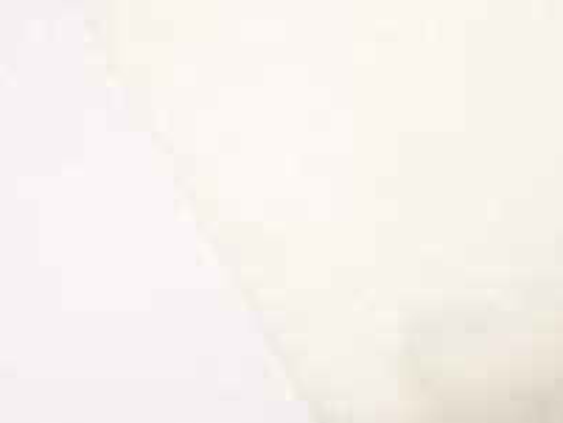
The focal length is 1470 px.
Looking at this photo, would you say the surface at (60, 119) is nearer to the camera than the surface at (511, 77)? (Y/N)
=> Y
Assess if the surface at (9, 169) is at a larger distance from the camera than the surface at (343, 200). (Y/N)
=> N
Depth to the surface at (527, 189), please. Measure in meters. Roughly is fine. Leave out the unit.
=> 1.7
Let me know the depth of the surface at (435, 337). Measure in meters. Roughly is fine. Leave out the unit.
=> 1.8
